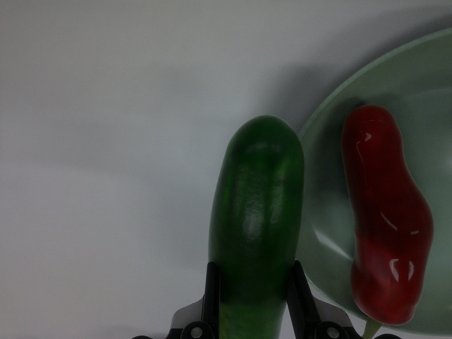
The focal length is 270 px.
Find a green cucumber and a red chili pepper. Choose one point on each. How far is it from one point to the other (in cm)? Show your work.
Green cucumber: at (255, 233), depth ≈ 12.0 cm
Red chili pepper: at (399, 277), depth ≈ 15.5 cm
Gap in the image plane ≈ 9.1 cm
Depth gap = 15.5 - 12.0 = 3.5 cm
Distance = √(gap in the image plane² + depth gap²) = √(9.1² + 3.5²) = 9.7 cm
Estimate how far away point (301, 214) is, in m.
0.130
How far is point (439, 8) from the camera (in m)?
0.148
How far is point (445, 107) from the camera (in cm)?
16.2
